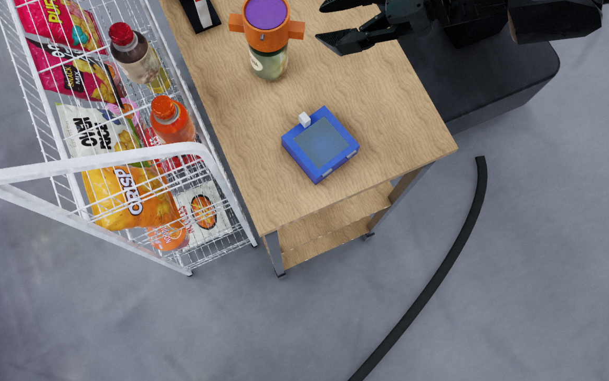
Q: Camera-to-white wire rack @ (2, 178) range? Answer in a sentence.
A: The white wire rack @ (2, 178) has a depth from the camera of 569 mm.
Q: Camera-to-bottle @ (140, 67) range? Answer in a sentence.
A: The bottle @ (140, 67) has a depth from the camera of 870 mm.
Q: Camera-to-orange container @ (281, 38) range? Answer in a sentence.
A: The orange container @ (281, 38) has a depth from the camera of 739 mm.
Q: Camera-to-point at (252, 330) range? Answer in a sentence.
A: The point at (252, 330) has a depth from the camera of 1630 mm.
Q: Camera-to-disc @ (270, 17) range? Answer in a sentence.
A: The disc @ (270, 17) has a depth from the camera of 720 mm.
Q: Camera-to-point at (419, 6) range? Answer in a sentence.
A: The point at (419, 6) has a depth from the camera of 631 mm.
Q: In terms of depth, which comes first from the camera: the point at (573, 256) or the point at (268, 30)? Answer in a sentence.
A: Of the point at (573, 256) and the point at (268, 30), the shallower in depth is the point at (268, 30).
